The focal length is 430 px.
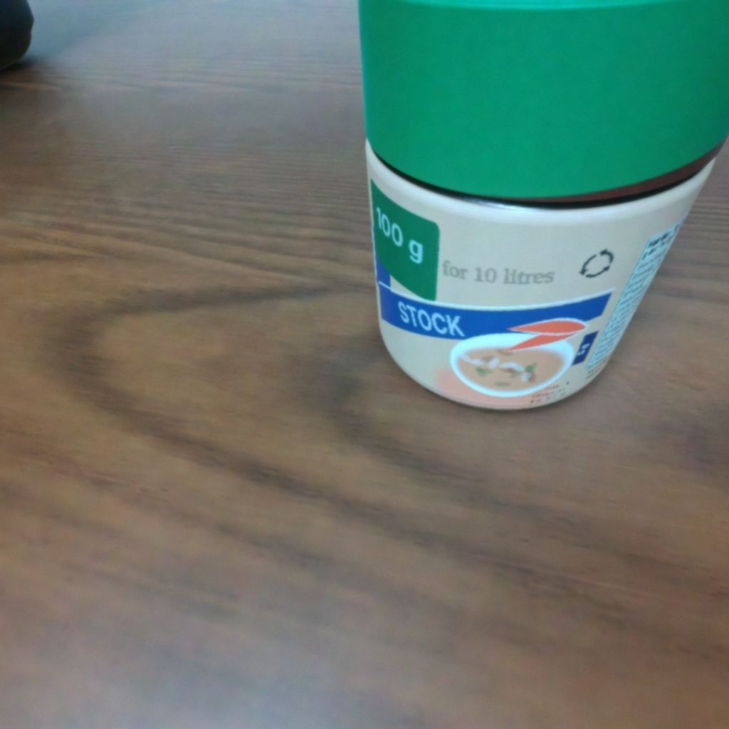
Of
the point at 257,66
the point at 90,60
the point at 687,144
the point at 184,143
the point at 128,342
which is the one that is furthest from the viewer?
the point at 90,60

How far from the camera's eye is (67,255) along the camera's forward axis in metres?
0.179

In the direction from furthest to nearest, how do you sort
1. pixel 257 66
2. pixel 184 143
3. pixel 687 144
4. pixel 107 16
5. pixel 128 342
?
pixel 107 16 > pixel 257 66 > pixel 184 143 > pixel 128 342 > pixel 687 144

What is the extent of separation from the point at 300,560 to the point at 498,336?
64mm

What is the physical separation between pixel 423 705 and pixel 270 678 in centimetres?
2.8

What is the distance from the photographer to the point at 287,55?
1.099 ft

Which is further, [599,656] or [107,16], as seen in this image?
[107,16]

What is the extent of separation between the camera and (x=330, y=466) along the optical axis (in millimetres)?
109

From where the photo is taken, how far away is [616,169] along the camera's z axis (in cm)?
6.2

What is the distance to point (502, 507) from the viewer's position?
0.098 meters

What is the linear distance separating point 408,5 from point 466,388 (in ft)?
0.244

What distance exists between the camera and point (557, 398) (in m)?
0.107

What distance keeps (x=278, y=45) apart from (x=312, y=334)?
33.4 cm

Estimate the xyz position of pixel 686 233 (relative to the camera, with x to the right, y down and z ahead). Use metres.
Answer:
(0.116, -0.047, 0.156)

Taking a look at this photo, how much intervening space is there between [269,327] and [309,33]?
35.3 centimetres

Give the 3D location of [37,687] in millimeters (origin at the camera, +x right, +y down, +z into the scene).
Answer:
(-63, 62, 84)

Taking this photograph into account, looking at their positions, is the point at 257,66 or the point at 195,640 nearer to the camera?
the point at 195,640

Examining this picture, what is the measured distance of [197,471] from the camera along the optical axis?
0.111 metres

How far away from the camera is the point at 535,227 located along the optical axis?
6.9 centimetres

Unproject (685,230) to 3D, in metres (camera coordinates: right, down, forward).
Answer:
(0.117, -0.049, 0.158)

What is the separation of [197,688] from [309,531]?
0.034 meters

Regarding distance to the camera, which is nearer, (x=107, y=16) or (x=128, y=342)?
(x=128, y=342)

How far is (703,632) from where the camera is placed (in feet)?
0.265
